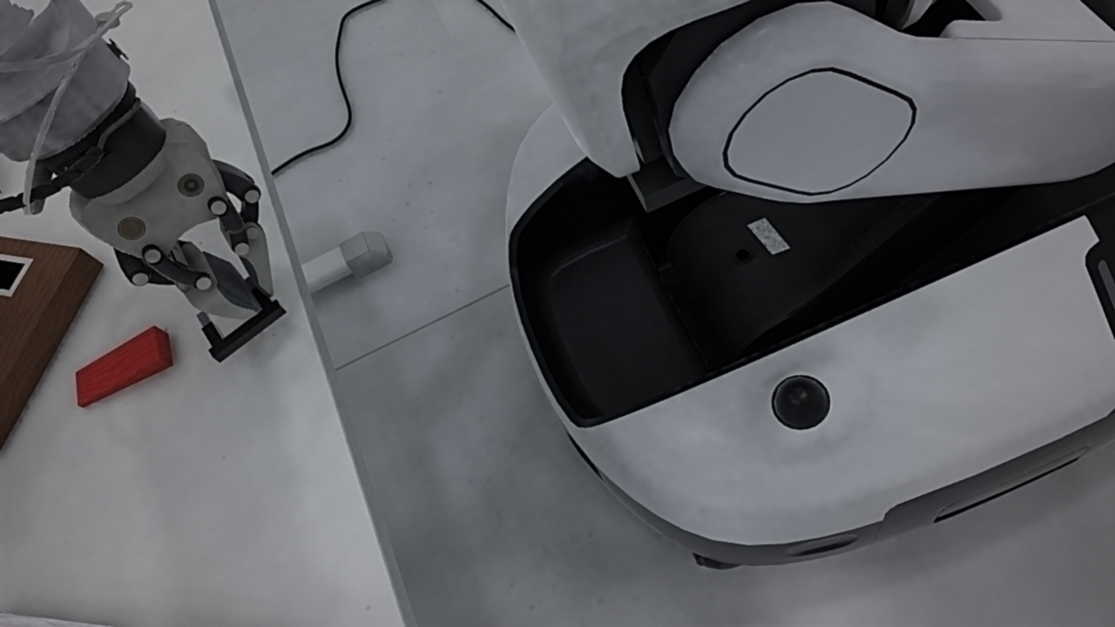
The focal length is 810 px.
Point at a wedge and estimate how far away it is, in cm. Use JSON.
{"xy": [143, 352], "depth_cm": 53.7}
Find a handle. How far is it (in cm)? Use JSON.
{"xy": [245, 333], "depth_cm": 50.5}
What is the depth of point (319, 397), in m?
0.51
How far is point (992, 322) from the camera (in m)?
0.69
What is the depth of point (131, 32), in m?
0.72
